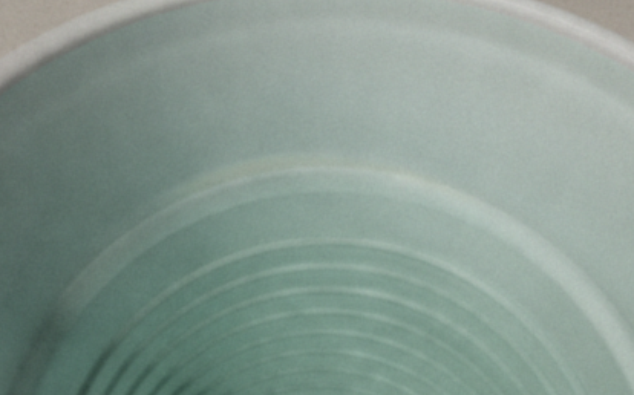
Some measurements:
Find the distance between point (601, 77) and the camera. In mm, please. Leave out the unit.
86
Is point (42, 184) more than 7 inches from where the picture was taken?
No
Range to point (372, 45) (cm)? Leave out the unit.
9.7
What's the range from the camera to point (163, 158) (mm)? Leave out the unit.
100
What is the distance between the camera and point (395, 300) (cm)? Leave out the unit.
12.8
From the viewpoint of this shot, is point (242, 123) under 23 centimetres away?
Yes
